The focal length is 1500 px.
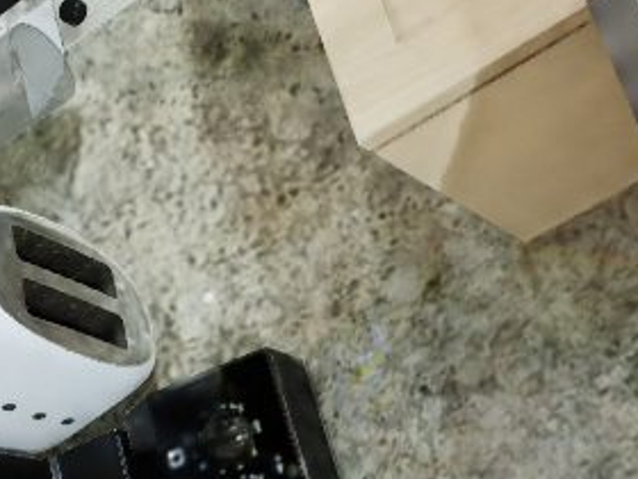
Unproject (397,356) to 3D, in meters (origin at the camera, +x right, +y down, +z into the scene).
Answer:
(0.074, 0.110, 1.404)

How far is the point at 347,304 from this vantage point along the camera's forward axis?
144.9 centimetres

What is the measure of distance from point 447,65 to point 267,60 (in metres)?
0.500

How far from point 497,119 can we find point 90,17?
719mm

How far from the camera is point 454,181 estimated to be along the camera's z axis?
1219mm

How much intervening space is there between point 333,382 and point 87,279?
28.1cm

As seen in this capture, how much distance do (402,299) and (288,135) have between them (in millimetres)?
231

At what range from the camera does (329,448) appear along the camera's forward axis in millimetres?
1412

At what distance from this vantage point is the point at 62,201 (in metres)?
1.688

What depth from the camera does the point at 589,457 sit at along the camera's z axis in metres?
1.275

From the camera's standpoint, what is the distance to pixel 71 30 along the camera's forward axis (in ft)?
5.709

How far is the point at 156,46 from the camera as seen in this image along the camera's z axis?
1.669 metres

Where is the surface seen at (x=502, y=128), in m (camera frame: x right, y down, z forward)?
(0.142, -0.085, 1.166)

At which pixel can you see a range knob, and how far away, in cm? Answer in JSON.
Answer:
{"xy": [226, 432], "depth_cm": 135.9}

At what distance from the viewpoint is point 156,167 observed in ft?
5.333
